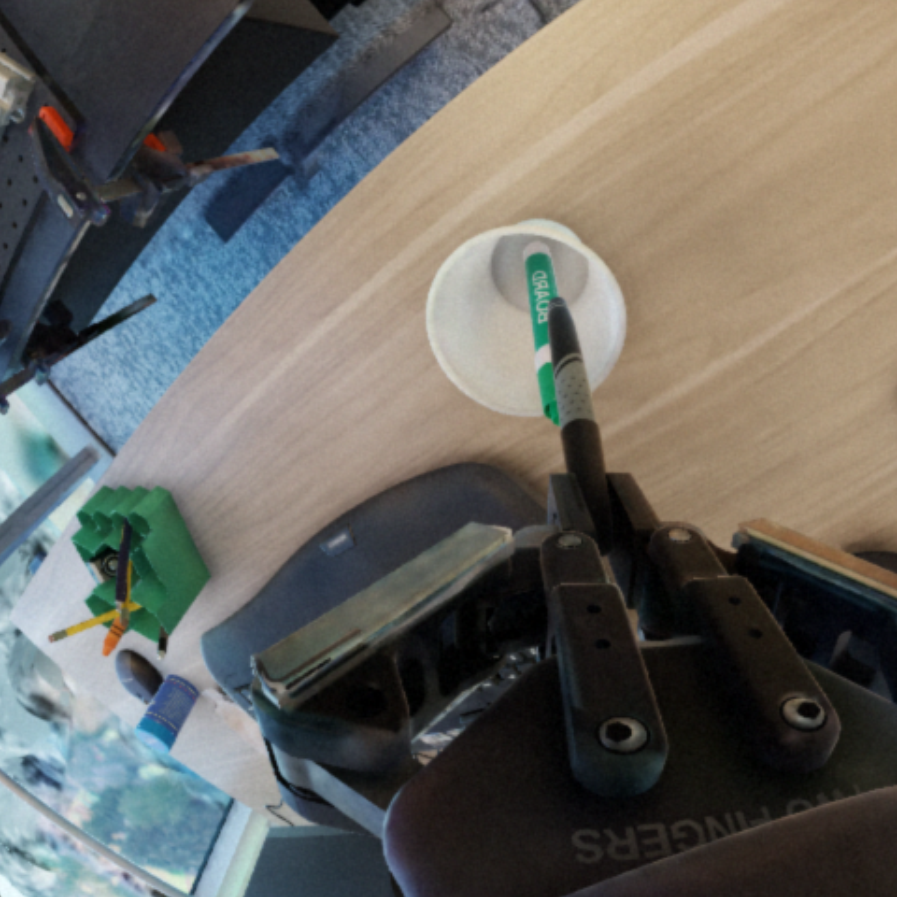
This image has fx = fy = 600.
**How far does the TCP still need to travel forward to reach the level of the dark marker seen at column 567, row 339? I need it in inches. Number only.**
2.5

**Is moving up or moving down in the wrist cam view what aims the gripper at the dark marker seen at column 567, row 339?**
up

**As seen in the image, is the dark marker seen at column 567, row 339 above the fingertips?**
yes

